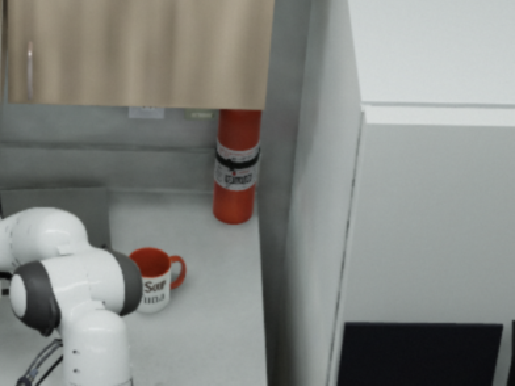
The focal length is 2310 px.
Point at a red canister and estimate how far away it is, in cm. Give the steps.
Location: (237, 170)
Edge pixels: (215, 165), (257, 167)
Apparent span = √((257 - 215)² + (167 - 165)²) = 42 px
Real span ≈ 8.1 cm
Depth = focal length × real span / apparent span = 2310 × 8.1 / 42 = 445.5 cm
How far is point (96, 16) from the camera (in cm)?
388.0
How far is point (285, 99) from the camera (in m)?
4.466
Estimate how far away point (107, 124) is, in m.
4.503
